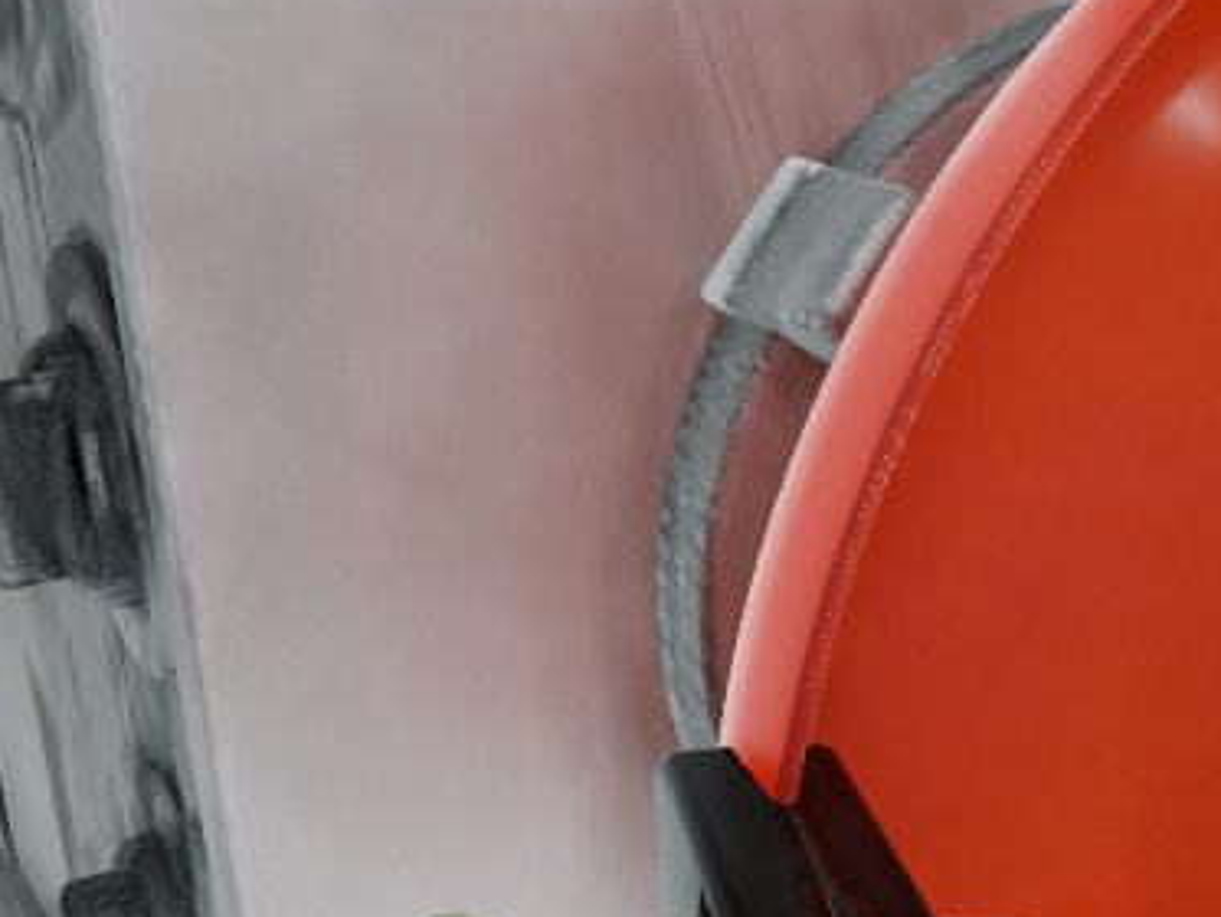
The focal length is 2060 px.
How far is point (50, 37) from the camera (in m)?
0.26
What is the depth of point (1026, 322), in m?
0.17
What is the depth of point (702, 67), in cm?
23.2
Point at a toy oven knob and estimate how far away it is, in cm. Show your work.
Pixel: (34, 473)
Opposite edges: (32, 343), (67, 575)
Apparent span = √((67 - 32)² + (575 - 343)²) = 235 px
Real span ≈ 3.3 cm
Depth = focal length · real span / apparent span = 2060 · 3.3 / 235 = 28.9 cm
